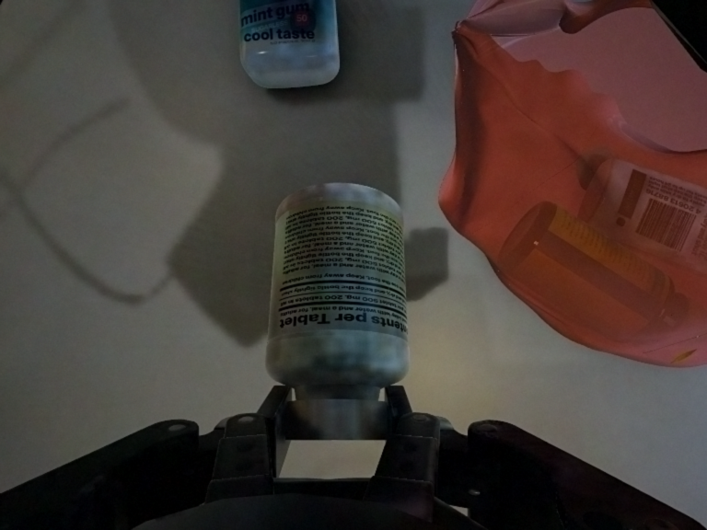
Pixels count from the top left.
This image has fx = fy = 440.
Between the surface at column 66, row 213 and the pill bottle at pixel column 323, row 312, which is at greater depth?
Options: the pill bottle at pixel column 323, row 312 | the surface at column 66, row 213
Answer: the surface at column 66, row 213
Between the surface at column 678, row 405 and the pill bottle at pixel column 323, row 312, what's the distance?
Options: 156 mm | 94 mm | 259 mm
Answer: 259 mm
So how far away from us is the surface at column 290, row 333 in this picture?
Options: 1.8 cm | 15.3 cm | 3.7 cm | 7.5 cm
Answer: 15.3 cm
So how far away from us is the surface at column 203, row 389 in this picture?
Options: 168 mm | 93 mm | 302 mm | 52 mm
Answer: 302 mm
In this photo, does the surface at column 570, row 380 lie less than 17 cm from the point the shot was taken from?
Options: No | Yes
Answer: No
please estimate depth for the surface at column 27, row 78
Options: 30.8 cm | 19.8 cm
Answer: 30.8 cm
